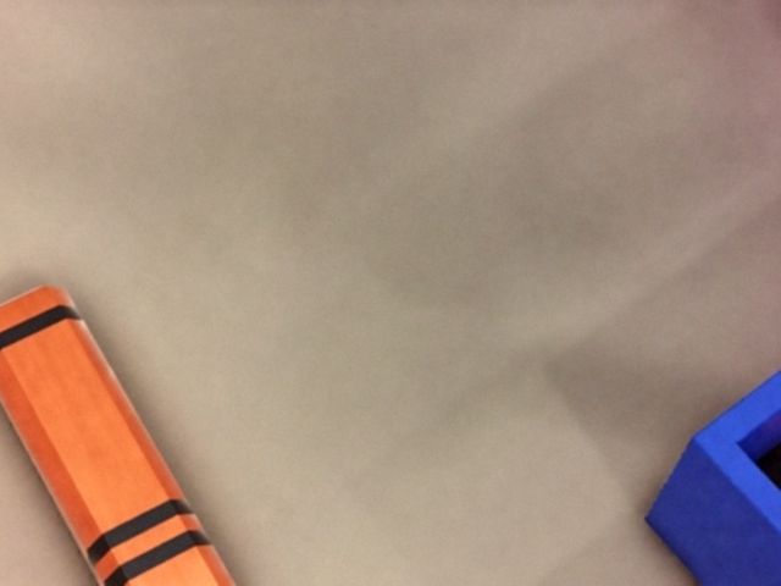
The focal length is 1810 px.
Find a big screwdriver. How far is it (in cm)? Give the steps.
Location: (117, 538)
Endpoints: (45, 485), (145, 428)
Apparent size = √((145 − 45)² + (485 − 428)²) = 115 px
True size ≈ 1.9 cm
Depth = focal length × true size / apparent size = 1810 × 1.9 / 115 = 29.9 cm
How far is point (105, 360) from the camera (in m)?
0.306
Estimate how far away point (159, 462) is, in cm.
29.7
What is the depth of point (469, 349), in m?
0.324
